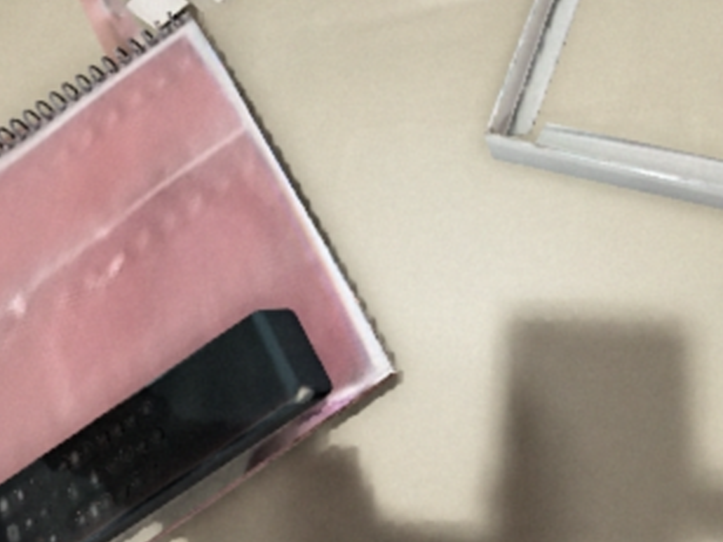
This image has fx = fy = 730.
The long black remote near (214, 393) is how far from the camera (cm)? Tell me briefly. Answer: About 31.9cm from the camera.
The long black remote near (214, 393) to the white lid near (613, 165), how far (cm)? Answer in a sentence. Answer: The distance is about 18.7cm.
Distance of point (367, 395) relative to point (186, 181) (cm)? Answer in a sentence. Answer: That's roughly 13.8cm.
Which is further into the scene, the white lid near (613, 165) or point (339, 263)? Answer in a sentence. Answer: That would be point (339, 263).
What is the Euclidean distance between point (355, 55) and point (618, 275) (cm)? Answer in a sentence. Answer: It comes to 17.2cm.
